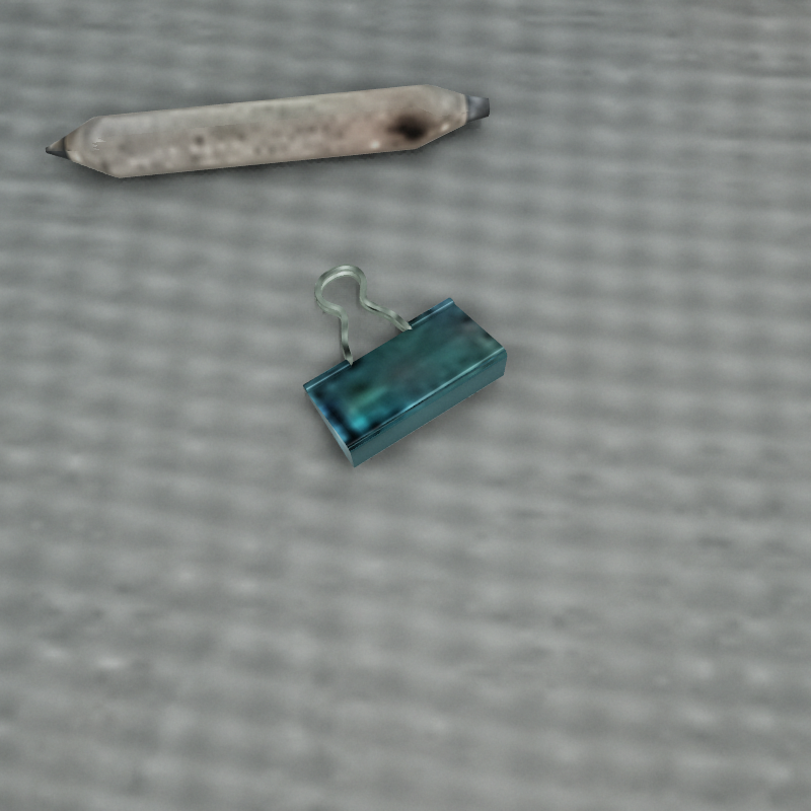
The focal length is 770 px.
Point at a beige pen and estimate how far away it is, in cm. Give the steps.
Position in the image: (116, 153)
Edge pixels: (47, 153), (489, 109)
Span in the image = sqrt((489 - 47)^2 + (153 - 109)^2) = 444 px
Actual span ≈ 9.1 cm
Distance = focal length * actual span / span in the image = 770 * 9.1 / 444 = 15.8 cm
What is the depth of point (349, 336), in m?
0.153
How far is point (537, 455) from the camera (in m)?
0.145
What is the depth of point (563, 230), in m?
0.158
